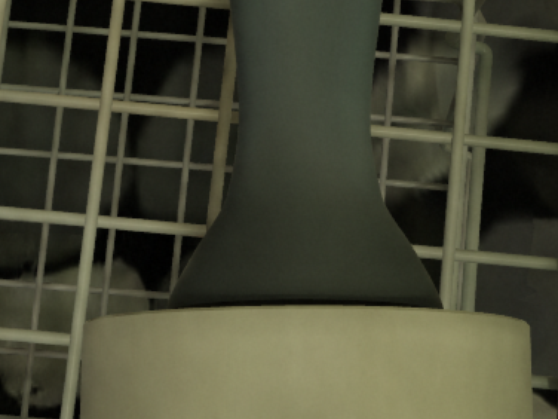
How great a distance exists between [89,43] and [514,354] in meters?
0.439

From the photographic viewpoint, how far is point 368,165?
0.484 feet

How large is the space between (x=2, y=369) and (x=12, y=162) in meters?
0.113

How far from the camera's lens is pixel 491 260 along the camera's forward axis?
239 millimetres

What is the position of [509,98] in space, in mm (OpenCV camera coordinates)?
(133, -64, 615)

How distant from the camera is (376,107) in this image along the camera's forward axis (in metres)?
0.584

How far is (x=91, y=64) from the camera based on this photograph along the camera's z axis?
54.0 centimetres

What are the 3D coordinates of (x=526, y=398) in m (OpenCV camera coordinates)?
(0.031, 0.024, 0.132)

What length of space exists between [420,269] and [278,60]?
0.035 meters

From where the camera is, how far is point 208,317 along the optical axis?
0.393ft

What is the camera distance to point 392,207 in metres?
0.596

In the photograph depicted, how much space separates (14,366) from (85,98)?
0.361m

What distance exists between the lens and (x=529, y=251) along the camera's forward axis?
0.600 meters

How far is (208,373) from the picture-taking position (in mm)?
118

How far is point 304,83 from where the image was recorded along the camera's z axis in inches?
5.73

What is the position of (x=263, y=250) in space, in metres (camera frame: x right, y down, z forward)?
(-0.002, 0.005, 0.134)
